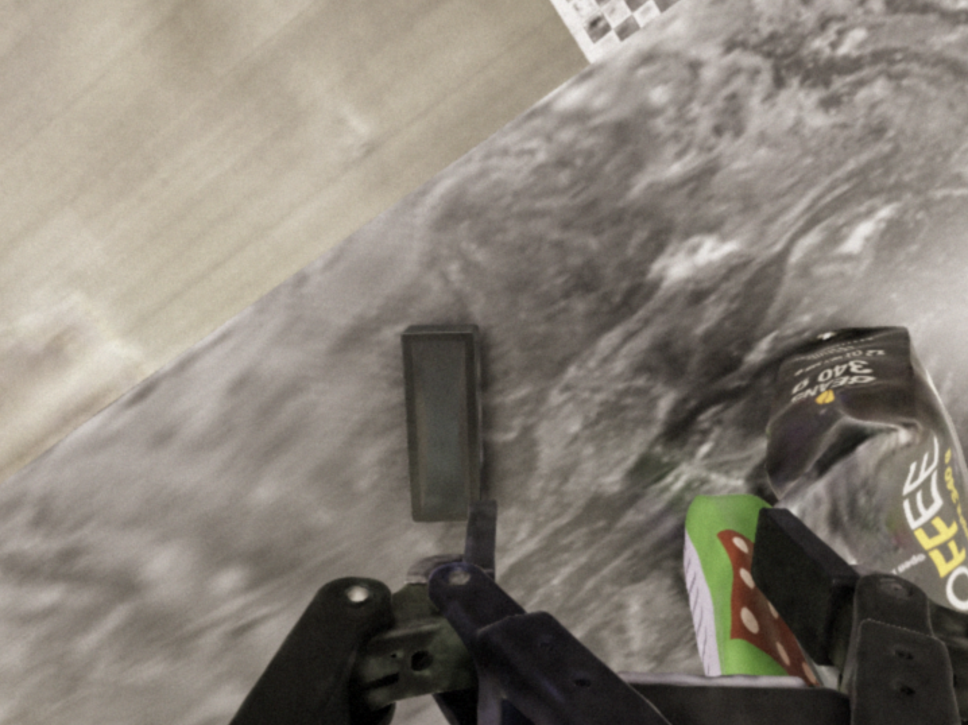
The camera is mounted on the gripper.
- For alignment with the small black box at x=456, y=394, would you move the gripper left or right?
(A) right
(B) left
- B
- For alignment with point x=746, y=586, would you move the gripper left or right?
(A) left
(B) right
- B
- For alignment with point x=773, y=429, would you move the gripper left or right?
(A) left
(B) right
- B
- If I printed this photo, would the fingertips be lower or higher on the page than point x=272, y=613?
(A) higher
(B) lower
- A
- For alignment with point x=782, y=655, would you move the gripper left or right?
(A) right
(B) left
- A
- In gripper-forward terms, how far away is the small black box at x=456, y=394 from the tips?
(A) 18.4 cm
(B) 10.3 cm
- A
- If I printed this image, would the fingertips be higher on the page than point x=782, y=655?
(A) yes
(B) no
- A
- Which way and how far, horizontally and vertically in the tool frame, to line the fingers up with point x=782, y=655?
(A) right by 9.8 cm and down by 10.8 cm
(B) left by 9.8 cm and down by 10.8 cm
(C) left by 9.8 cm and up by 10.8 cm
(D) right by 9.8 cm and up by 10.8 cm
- A
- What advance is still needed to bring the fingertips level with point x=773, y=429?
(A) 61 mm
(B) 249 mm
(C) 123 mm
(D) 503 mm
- C
